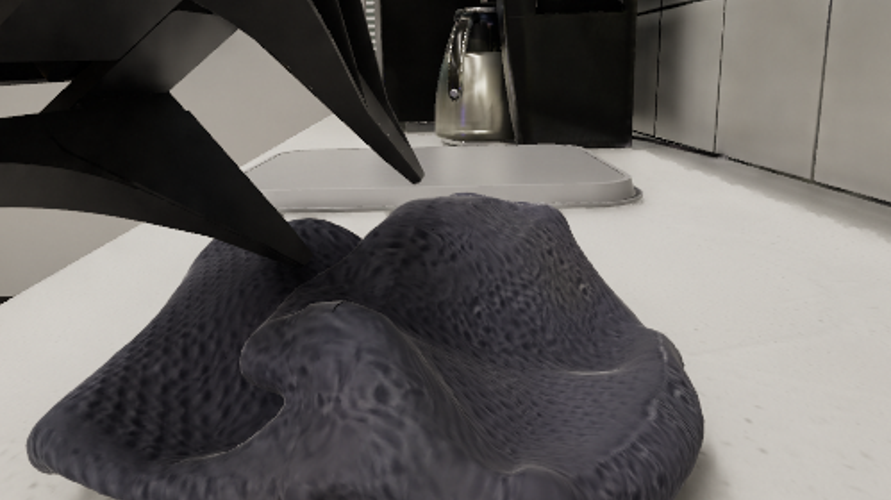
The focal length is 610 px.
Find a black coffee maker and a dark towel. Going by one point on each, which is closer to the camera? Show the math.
Black coffee maker: at (550, 47), depth ≈ 86.2 cm
Dark towel: at (531, 406), depth ≈ 17.0 cm
Depths: 17.0 < 86.2
Answer: dark towel
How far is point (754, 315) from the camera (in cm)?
30.3
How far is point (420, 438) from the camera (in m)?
0.123
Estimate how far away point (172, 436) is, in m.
0.168
